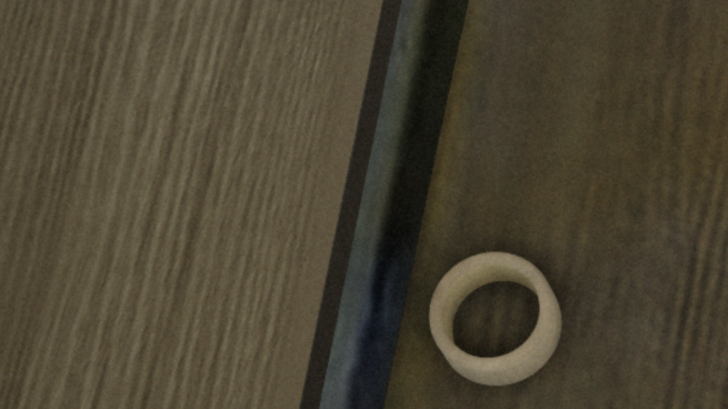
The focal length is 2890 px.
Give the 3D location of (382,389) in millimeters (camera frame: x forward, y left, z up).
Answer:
(933, -6, -60)

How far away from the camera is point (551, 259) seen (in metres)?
0.93

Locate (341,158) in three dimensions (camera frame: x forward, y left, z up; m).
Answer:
(0.813, 0.006, 0.013)

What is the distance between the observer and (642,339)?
0.91m

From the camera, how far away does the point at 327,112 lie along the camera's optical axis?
82.0cm

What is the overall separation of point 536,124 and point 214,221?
171 millimetres

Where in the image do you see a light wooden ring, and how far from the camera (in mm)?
[443,296], 920 mm

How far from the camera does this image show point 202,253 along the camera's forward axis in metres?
0.81

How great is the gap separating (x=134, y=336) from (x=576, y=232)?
0.607 ft

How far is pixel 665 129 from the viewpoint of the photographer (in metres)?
0.94

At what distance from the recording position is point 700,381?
0.90 m

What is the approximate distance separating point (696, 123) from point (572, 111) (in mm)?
42

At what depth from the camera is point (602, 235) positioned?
3.055ft

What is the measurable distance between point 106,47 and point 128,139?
3.2cm

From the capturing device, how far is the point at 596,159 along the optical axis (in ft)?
3.09

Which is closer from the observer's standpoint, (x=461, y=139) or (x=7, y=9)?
(x=7, y=9)

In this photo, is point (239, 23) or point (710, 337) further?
point (710, 337)
